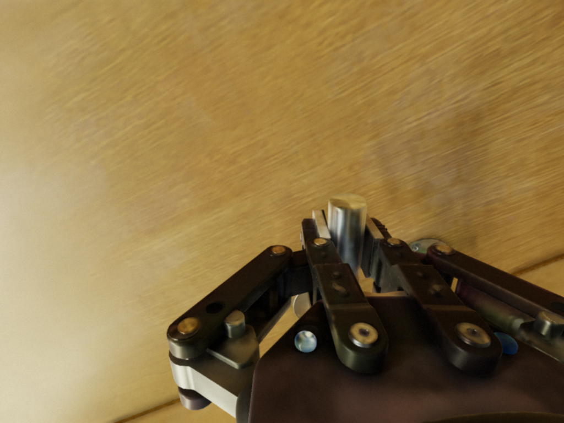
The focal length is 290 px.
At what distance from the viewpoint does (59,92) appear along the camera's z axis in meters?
0.148

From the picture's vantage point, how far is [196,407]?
8.3 centimetres

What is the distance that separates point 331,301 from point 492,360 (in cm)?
3.7

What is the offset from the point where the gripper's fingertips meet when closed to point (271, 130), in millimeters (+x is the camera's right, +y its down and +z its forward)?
(-39, -55, -2)

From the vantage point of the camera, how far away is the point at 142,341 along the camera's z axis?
241 millimetres

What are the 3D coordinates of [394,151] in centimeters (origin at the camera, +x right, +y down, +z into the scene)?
(7.0, -3.7, 17.7)

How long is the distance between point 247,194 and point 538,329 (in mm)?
147

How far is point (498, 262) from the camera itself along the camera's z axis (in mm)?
228

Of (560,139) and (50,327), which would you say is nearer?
(560,139)

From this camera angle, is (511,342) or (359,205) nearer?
(511,342)

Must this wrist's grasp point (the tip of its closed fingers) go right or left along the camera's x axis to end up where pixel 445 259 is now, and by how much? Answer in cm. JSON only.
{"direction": "right", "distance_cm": 3.0}

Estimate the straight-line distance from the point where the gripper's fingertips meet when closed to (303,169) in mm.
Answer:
41

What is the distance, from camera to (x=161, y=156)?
0.550 feet

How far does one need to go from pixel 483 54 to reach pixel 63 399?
42.6 centimetres

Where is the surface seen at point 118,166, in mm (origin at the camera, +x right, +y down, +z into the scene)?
(-96, -27, 169)

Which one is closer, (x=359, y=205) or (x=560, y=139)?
(x=359, y=205)

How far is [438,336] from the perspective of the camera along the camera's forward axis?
0.070 meters

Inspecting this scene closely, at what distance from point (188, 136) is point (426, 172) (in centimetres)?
15.0

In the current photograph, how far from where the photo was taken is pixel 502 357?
2.74 inches

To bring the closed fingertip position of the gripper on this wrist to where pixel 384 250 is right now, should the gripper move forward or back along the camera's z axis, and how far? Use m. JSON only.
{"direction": "back", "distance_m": 0.052}

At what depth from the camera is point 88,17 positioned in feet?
0.440

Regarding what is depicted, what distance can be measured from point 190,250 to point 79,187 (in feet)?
0.252

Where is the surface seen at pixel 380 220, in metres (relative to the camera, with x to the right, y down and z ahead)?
(0.069, 0.006, 0.201)

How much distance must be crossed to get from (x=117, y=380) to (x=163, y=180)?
211 millimetres

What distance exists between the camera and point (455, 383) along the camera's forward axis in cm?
6.3

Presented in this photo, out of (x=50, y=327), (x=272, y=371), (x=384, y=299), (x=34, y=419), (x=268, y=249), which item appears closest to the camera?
(x=272, y=371)

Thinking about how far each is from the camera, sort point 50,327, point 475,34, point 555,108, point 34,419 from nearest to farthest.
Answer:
point 475,34 < point 555,108 < point 50,327 < point 34,419
